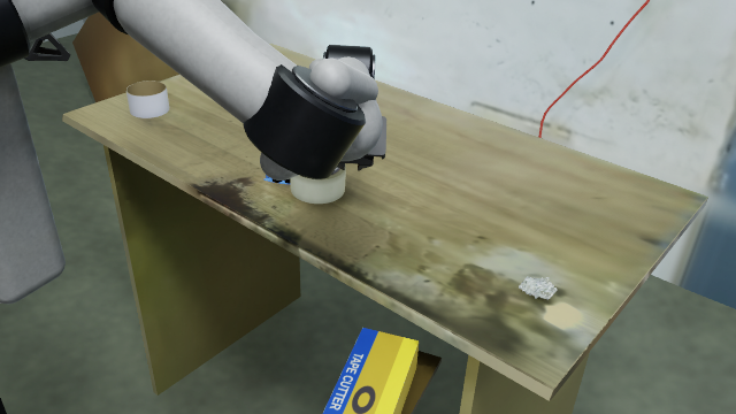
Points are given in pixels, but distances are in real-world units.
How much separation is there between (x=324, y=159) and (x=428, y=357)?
540mm

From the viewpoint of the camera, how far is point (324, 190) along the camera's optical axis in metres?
1.124

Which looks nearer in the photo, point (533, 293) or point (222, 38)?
point (222, 38)

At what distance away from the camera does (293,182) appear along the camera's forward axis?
1.137m

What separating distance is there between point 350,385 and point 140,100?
785 mm

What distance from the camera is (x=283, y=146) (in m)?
0.544

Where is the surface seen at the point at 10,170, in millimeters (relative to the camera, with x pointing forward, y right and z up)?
(728, -382, 39)

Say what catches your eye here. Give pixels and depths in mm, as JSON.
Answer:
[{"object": "white cardboard tape core", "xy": [148, 99], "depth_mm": 1369}]

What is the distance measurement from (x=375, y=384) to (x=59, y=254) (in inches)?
16.81

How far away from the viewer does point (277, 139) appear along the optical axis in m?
0.544

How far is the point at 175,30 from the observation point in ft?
1.860

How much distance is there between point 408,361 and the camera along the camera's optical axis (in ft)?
3.049

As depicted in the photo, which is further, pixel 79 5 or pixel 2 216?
pixel 2 216

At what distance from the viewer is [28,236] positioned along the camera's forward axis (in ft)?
2.535

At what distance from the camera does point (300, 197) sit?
113.9cm

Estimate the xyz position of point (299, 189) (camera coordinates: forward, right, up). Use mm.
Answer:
(1132, -114, 30)

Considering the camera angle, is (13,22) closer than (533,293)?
Yes

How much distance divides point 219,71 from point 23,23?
0.178 metres
